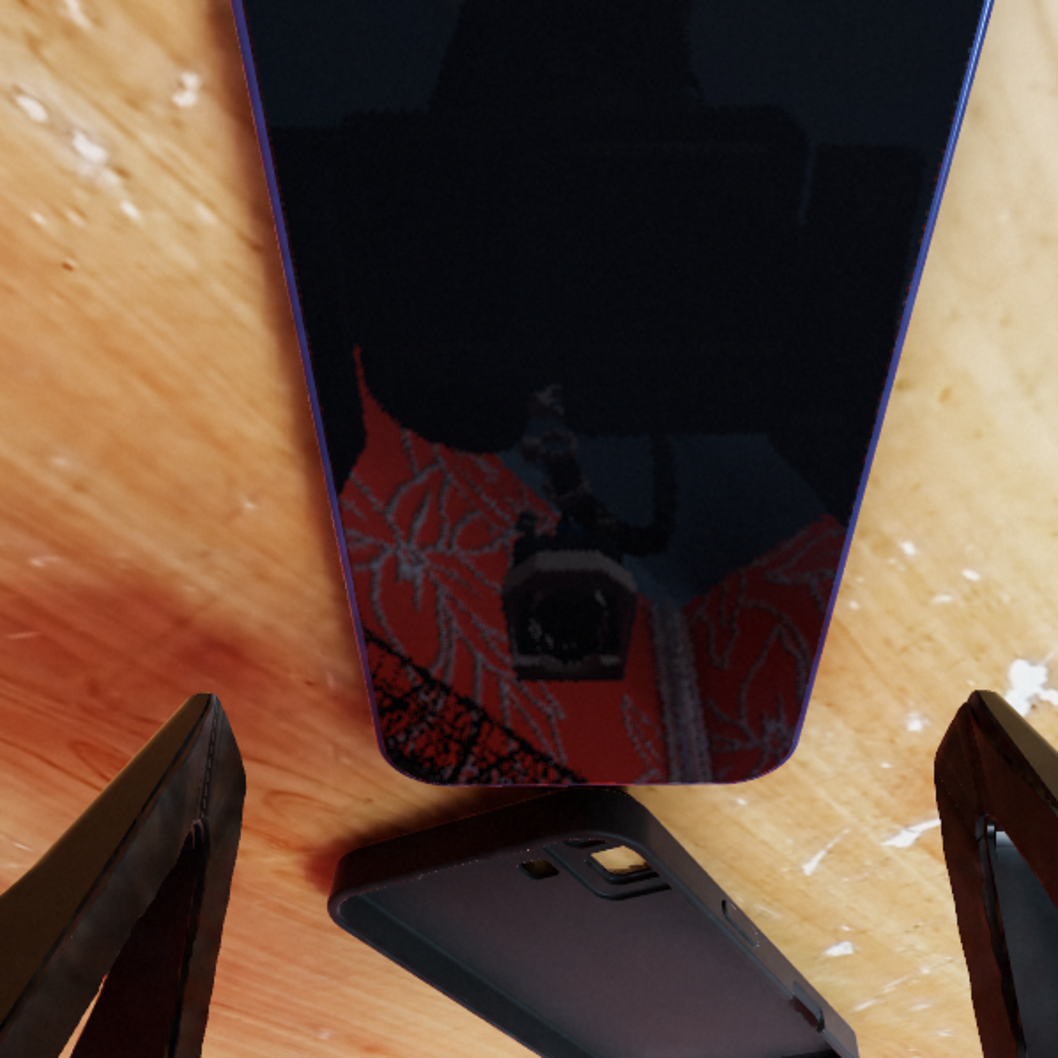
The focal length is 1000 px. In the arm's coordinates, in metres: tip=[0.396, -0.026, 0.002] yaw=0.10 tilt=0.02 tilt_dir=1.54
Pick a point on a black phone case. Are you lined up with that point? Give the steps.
Black phone case: pixel (570, 966)
Going straight down, the gripper lands at: (591, 599)
Error right in the image ≈ -0.004 m
Error up in the image ≈ -0.136 m
Image right, in the arm's axes = (cos(yaw), sin(yaw)) = (cos(0.10), sin(0.10)) = (0.995, 0.100)
Image up, in the arm's axes = (-sin(yaw), cos(yaw)) = (-0.100, 0.995)
Move = error right × image right + error up × image up = -0.004 × (0.995, 0.100) + (-0.136) × (-0.100, 0.995) = (0.010, -0.136) m
New position = tip + move = (0.396, -0.026) + (0.010, -0.136) = (0.406, -0.162) m
Distance to move = √(0.010² + (-0.136)²) = 0.136 m
Lined up (within 0.02 m)? 0.136 ≥ 0.02, so no
